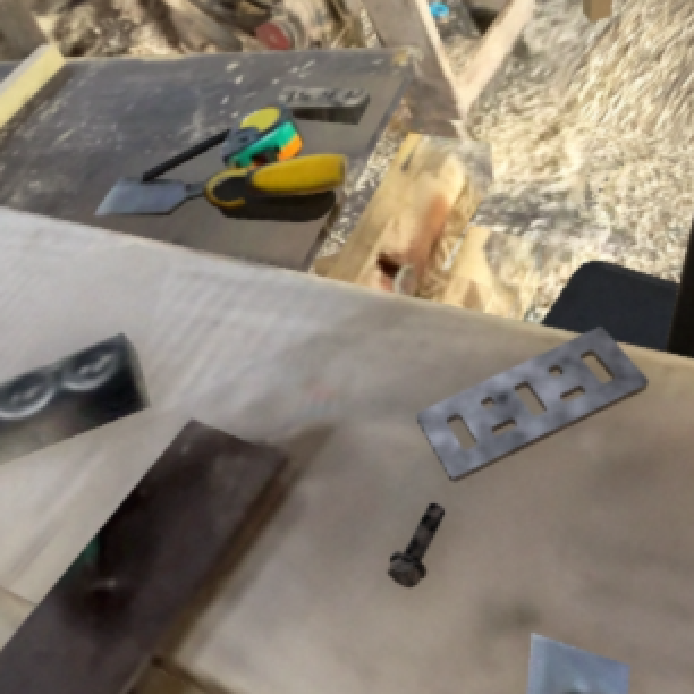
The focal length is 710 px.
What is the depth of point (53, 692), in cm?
19.5
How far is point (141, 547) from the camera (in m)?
0.22
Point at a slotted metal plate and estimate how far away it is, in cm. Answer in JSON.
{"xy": [565, 384], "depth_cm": 22.3}
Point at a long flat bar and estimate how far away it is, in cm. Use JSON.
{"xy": [109, 663], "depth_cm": 19.7}
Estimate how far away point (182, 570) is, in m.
0.21
